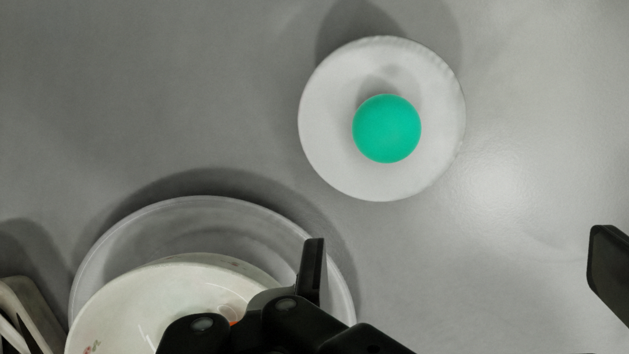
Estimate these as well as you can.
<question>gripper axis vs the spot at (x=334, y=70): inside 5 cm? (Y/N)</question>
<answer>N.</answer>
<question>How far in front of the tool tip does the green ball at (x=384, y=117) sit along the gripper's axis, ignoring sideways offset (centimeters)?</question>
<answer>About 9.3 cm.</answer>
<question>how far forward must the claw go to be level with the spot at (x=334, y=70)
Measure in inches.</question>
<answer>About 5.2 in.</answer>
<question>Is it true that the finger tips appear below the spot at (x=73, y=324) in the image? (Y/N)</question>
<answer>N.</answer>
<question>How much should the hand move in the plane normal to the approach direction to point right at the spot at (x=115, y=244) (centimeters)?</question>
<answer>21.2 cm to the left, 8.4 cm down.</answer>
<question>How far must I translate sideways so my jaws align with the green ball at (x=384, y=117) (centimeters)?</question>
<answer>1.6 cm to the left.</answer>
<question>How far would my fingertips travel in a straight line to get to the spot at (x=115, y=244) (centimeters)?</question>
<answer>About 28.7 cm.</answer>
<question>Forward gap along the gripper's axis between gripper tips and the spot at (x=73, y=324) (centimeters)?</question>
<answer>About 11.9 cm.</answer>
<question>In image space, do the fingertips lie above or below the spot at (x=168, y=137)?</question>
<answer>Below.</answer>
